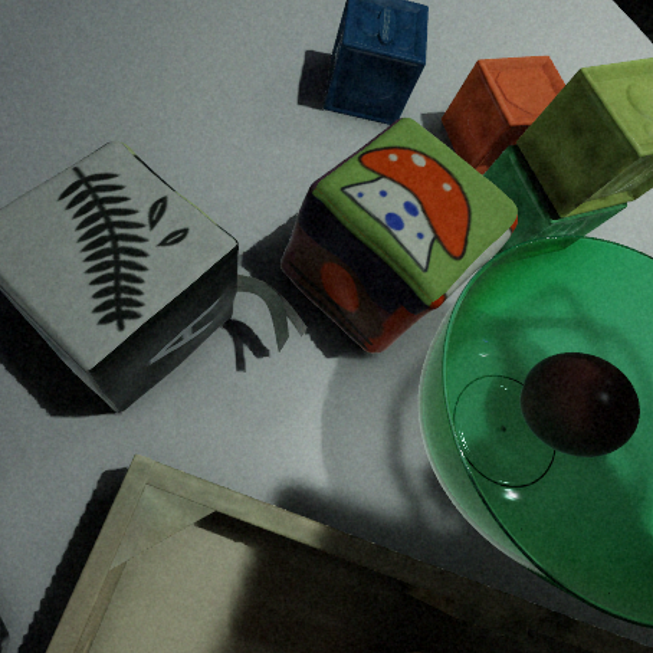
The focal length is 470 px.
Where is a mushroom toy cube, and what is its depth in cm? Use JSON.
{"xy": [373, 206], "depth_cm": 20.7}
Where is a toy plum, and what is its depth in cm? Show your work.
Location: (573, 393)
Edges: (579, 352), (579, 457)
Apparent span = 457 − 352 = 105 px
True span ≈ 5.1 cm
Distance from the camera = focal length × true span / apparent span = 470 × 5.1 / 105 = 22.8 cm
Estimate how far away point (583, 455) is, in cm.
23.3
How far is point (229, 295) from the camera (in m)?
0.226
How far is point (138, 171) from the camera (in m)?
0.202
